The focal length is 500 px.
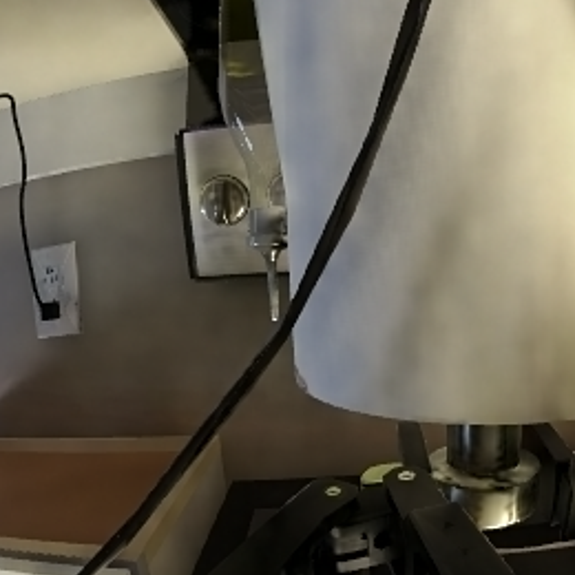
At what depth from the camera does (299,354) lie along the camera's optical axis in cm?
12.3

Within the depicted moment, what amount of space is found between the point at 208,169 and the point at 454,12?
44.0cm

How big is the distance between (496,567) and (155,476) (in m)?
0.544

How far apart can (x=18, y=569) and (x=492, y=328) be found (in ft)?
1.328

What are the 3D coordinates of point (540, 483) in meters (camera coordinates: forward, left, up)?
(0.127, -0.074, -0.057)

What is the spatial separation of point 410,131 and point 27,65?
0.597 meters

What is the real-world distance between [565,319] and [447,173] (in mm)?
34

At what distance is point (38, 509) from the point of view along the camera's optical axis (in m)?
0.460

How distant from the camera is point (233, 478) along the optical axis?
638mm

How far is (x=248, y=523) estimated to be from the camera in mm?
514

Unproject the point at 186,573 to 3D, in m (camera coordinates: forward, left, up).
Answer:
(0.431, 0.108, -0.274)

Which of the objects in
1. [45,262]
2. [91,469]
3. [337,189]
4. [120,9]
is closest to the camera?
[337,189]

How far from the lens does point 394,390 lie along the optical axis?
9.4 centimetres

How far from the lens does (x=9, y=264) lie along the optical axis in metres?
0.661

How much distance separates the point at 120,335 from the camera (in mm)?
647

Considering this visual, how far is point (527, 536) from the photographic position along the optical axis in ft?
1.342

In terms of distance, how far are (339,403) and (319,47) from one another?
0.078 m

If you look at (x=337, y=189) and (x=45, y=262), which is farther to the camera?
(x=45, y=262)

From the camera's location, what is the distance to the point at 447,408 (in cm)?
8.8

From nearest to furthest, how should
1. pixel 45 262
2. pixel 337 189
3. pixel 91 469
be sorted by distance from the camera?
pixel 337 189 < pixel 91 469 < pixel 45 262

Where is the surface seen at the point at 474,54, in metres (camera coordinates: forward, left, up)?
(0.082, -0.032, 0.044)

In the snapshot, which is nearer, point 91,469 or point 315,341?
point 315,341

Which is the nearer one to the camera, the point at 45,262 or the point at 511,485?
the point at 511,485
